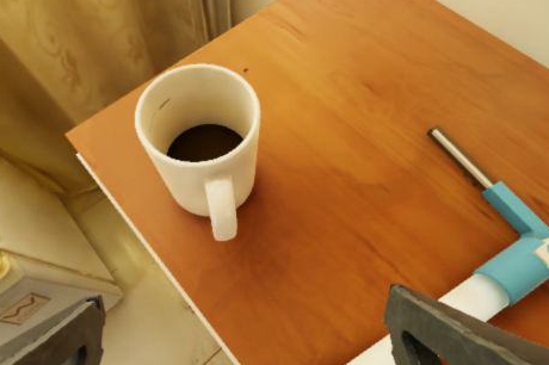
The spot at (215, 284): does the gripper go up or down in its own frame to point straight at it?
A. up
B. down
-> B
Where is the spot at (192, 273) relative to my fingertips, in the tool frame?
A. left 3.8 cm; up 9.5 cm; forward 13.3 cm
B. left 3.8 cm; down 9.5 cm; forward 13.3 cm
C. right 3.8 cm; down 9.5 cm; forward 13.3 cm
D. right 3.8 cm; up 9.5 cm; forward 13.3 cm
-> B
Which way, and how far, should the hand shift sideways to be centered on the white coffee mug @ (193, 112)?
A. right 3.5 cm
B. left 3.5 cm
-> B
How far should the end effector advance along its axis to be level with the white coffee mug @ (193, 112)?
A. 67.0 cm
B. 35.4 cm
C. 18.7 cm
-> C
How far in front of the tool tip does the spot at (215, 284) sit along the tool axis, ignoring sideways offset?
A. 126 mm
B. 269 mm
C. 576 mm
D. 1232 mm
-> A
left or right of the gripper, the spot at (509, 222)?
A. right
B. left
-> A
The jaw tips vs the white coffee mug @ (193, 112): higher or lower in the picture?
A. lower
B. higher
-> A
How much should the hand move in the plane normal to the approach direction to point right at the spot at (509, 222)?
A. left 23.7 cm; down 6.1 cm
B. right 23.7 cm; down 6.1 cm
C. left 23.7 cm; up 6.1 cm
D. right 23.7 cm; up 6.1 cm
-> B
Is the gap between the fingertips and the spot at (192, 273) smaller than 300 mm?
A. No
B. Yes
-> B
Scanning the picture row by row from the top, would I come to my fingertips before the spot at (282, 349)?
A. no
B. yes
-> B
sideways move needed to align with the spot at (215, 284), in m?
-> left 0.019 m
